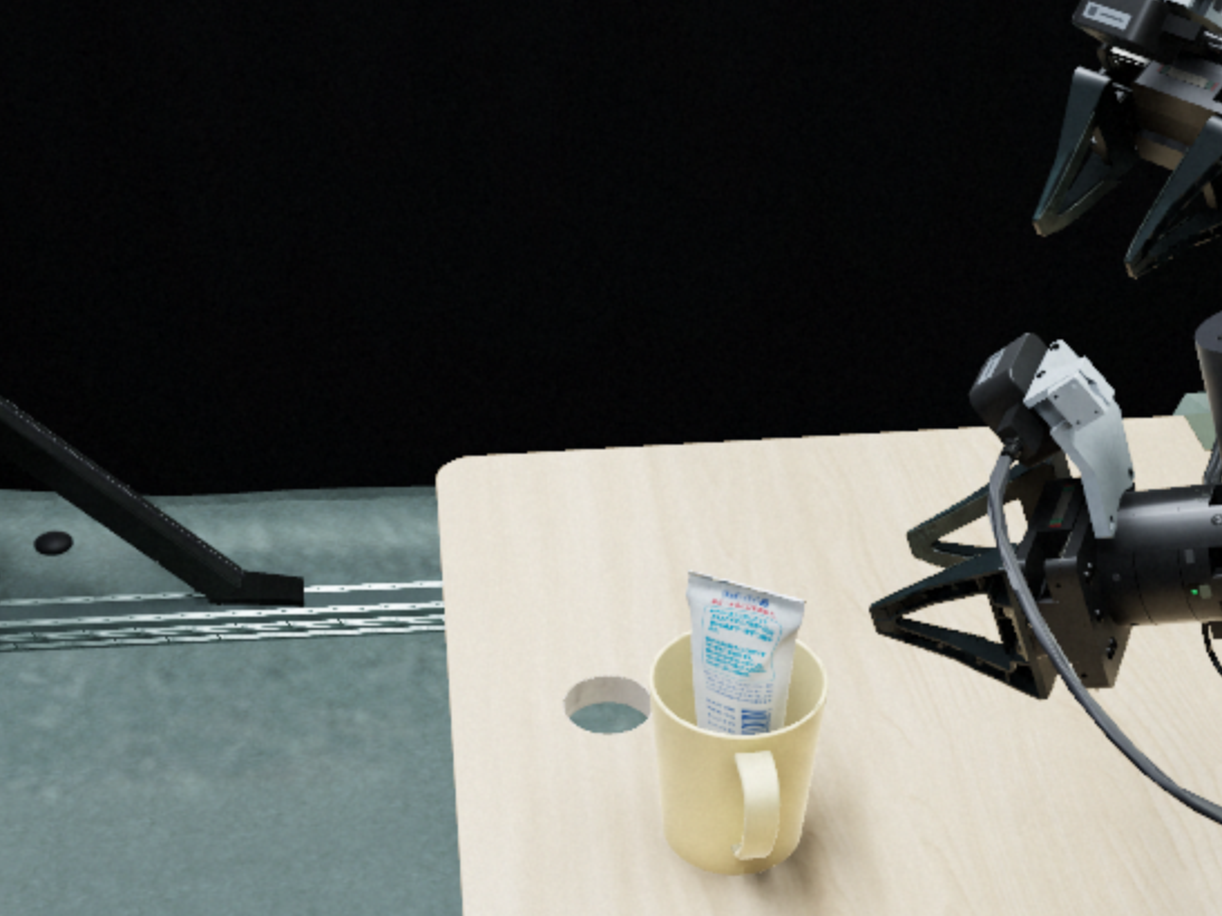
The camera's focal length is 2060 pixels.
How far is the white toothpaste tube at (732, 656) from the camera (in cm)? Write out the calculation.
Actual size ≈ 4.9 cm
Edge pixels: (692, 649), (792, 667)
Apparent size = sqrt((792 - 692)^2 + (667 - 649)^2) = 102 px
Depth = focal length * actual size / apparent size = 2060 * 4.9 / 102 = 99.0 cm
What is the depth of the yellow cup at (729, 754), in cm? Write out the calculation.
Actual size ≈ 7.8 cm
Edge pixels: (654, 748), (815, 761)
Apparent size = sqrt((815 - 654)^2 + (761 - 748)^2) = 162 px
Depth = focal length * actual size / apparent size = 2060 * 7.8 / 162 = 99.2 cm
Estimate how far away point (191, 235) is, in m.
2.253
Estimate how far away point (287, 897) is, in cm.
192.2
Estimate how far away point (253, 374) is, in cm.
236.5
